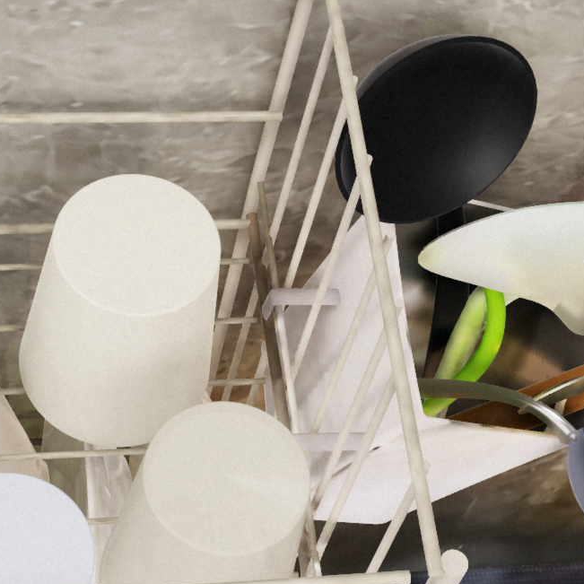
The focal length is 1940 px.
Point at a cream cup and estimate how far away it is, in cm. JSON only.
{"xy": [160, 284], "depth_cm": 65.6}
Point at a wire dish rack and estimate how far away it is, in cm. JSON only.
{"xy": [447, 567], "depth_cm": 54.2}
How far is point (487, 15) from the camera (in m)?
0.70
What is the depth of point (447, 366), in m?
0.77
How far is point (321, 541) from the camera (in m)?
0.67
